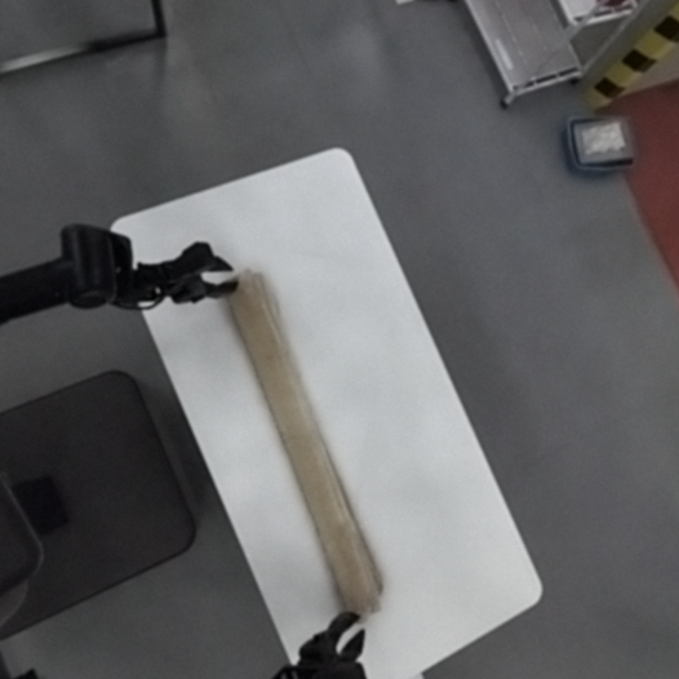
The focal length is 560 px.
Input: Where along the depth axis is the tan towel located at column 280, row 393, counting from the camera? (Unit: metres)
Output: 1.27 m
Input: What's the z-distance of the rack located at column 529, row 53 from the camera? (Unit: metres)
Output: 2.39 m
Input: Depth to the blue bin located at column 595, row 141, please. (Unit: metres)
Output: 2.37 m
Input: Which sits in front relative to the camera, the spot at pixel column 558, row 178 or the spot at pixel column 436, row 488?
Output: the spot at pixel column 436, row 488
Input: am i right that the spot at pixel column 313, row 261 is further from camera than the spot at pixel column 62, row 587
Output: nope
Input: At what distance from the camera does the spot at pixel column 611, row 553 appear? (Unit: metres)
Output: 2.18 m
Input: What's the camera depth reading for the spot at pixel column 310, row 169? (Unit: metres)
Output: 1.37 m
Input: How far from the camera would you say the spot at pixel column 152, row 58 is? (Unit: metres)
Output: 2.18 m
